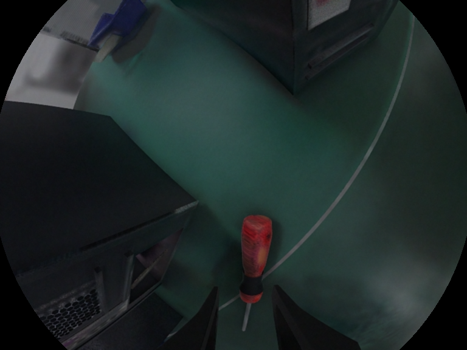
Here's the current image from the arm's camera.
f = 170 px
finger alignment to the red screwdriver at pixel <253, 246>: Right 9mm, then up 12mm
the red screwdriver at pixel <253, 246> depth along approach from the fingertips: 41mm
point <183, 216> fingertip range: 97mm
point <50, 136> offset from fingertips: Left 192mm, then up 122mm, then forward 17mm
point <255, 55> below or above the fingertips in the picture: Above
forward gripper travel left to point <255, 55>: 86mm
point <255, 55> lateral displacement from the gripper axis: Right 14mm
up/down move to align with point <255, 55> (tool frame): Up 193mm
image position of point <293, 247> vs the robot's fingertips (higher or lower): Higher
